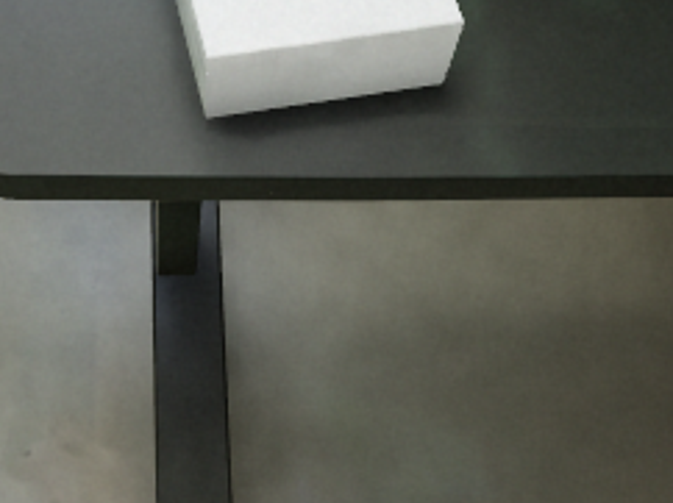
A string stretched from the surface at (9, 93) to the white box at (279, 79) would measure 3.7 in.
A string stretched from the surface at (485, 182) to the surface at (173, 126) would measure 4.5 in.
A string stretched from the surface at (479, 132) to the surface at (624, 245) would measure 35.4 in.
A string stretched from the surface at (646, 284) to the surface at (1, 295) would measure 27.1 in.
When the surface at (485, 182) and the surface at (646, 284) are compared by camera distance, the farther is the surface at (646, 284).
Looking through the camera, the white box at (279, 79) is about 15.4 in away.
